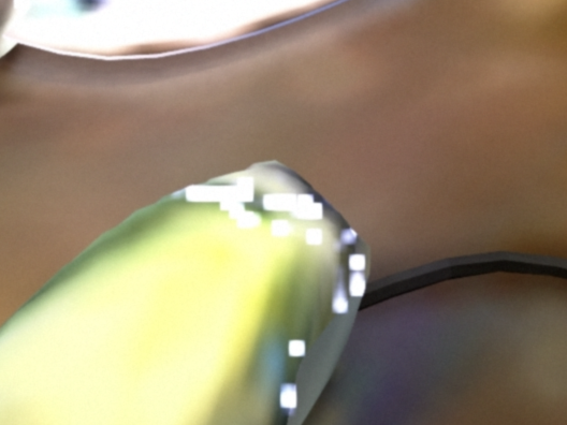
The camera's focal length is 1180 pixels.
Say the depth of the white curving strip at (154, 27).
approximately 32.0 cm
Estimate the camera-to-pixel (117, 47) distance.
approximately 31.0 cm
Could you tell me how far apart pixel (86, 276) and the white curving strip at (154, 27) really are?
approximately 14.5 cm
